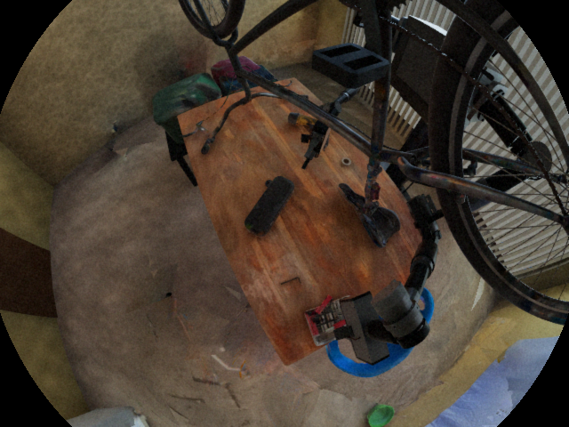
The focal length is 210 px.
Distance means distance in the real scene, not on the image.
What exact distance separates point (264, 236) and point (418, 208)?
1.533ft

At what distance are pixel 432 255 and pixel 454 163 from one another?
187mm

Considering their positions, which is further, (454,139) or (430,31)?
(430,31)

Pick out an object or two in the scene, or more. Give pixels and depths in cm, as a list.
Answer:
- black case [260, 227]: 64.1 cm
- small green bowl [380, 420]: 89.2 cm
- yellow cordless drill [307, 120]: 84.0 cm

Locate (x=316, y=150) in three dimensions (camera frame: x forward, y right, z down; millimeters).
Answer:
(693, 109, -217)

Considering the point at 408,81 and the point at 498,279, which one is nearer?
the point at 498,279

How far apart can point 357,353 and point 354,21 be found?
1.106 meters

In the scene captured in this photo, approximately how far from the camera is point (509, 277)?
251 mm

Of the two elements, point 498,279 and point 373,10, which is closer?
point 373,10

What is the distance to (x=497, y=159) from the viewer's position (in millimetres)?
232

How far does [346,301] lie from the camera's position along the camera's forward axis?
39.6 centimetres

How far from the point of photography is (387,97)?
1.078 ft

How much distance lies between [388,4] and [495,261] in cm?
53.4

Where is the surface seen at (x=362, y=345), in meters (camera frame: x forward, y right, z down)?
(0.344, 0.159, 0.269)

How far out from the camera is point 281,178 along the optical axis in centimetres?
71.2

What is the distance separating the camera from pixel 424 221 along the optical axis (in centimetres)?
44.6

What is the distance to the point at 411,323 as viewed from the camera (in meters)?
0.208

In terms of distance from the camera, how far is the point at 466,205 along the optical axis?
30.7cm
